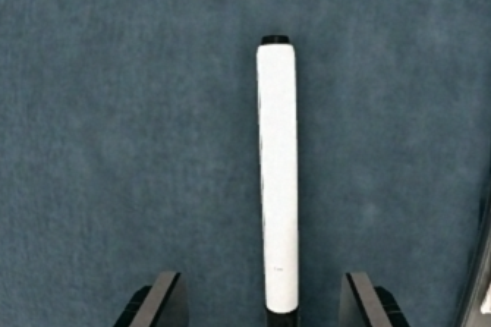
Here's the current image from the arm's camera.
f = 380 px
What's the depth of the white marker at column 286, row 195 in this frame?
14.6 cm

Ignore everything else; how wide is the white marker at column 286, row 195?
1.4 cm

